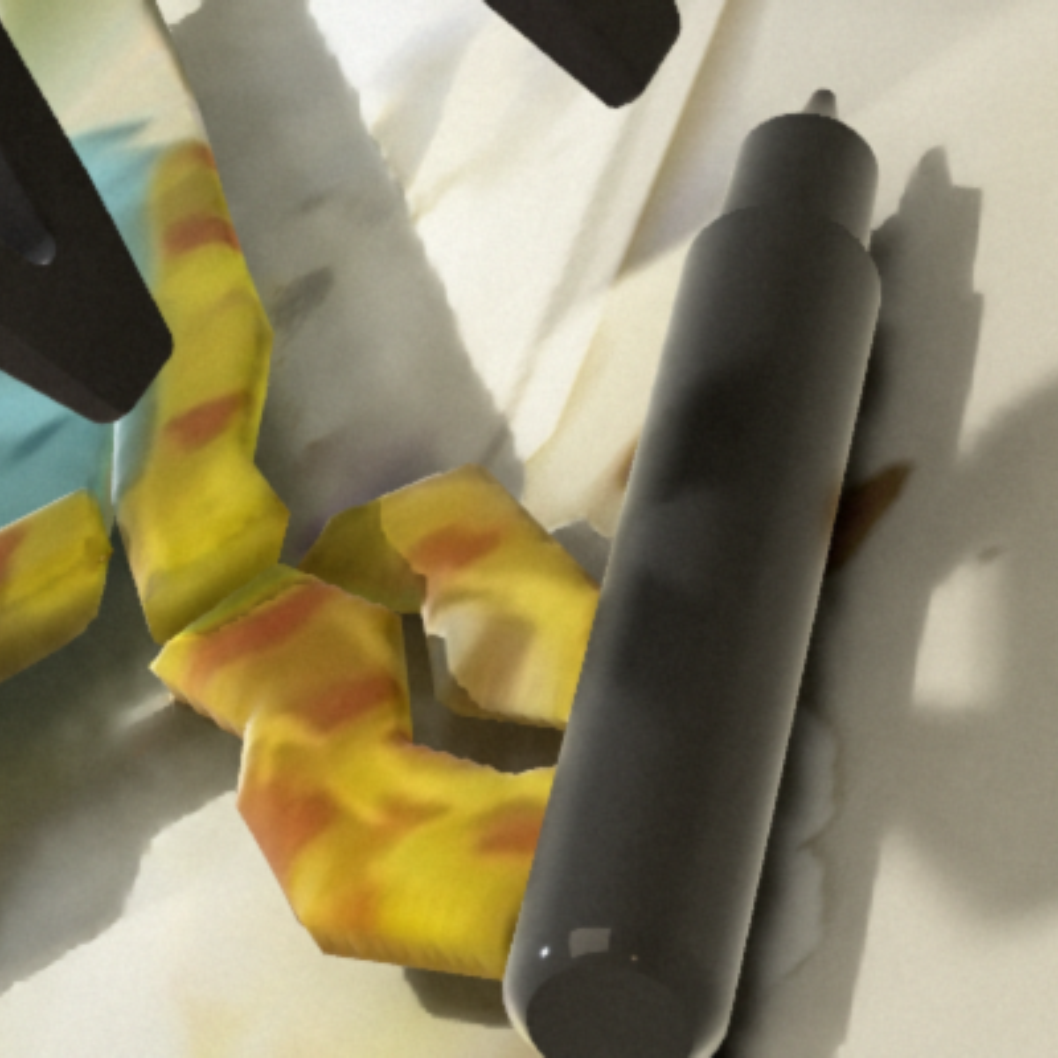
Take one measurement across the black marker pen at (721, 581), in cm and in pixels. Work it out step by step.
Actual size ≈ 1.9 cm
Opposite edges: (608, 557), (816, 601)
Apparent size = √((816 - 608)² + (601 - 557)²) = 213 px
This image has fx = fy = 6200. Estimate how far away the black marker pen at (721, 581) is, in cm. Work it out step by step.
Distance = focal length × actual size / apparent size = 6200 × 1.9 / 213 = 55.3 cm
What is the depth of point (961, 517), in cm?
55.2
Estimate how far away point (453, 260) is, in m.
0.677
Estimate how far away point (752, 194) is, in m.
0.589
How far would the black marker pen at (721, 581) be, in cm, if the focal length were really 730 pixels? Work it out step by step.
Distance = focal length × actual size / apparent size = 730 × 1.9 / 213 = 6.5 cm
